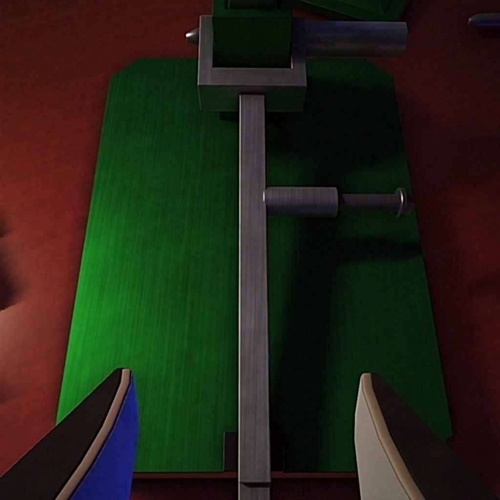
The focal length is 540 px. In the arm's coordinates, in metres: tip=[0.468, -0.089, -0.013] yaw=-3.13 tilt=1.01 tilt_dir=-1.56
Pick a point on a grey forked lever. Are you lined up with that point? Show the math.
Grey forked lever: at (242, 96)
Spot straight below the gripper: (247, 425)
Gap right in the picture ~ -0.001 m
Gap up in the picture ~ 0.097 m
Picture right, in the arm's axes = (cos(yaw), sin(yaw)) = (cos(-3.13), sin(-3.13)) = (-1.000, -0.012)
Picture up, in the arm's axes = (-sin(yaw), cos(yaw)) = (0.012, -1.000)
Move = gap right * picture right + gap up * picture up = -0.001 * (-1.000, -0.012) + 0.097 * (0.012, -1.000) = (0.002, -0.097) m
Goal = tip + move = (0.468, -0.089) + (0.002, -0.097) = (0.470, -0.186) m
Distance to move = sqrt(0.002**2 + (-0.097)**2) = 0.097 m
Lined up (within 0.02 m)? 0.097 >= 0.02, so no
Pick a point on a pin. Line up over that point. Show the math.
Pin: at (487, 22)
Spot straight below the gripper: (247, 425)
Gap right in the picture ~ 0.106 m
Gap up in the picture ~ 0.175 m
Picture right, in the arm's axes = (cos(yaw), sin(yaw)) = (cos(-3.13), sin(-3.13)) = (-1.000, -0.012)
Picture up, in the arm's axes = (-sin(yaw), cos(yaw)) = (0.012, -1.000)
Move = gap right * picture right + gap up * picture up = 0.106 * (-1.000, -0.012) + 0.175 * (0.012, -1.000) = (-0.104, -0.176) m
Goal = tip + move = (0.468, -0.089) + (-0.104, -0.176) = (0.364, -0.265) m
Distance to move = sqrt((-0.104)**2 + (-0.176)**2) = 0.204 m
Lined up already (within 0.02 m)? 0.204 >= 0.02, so no
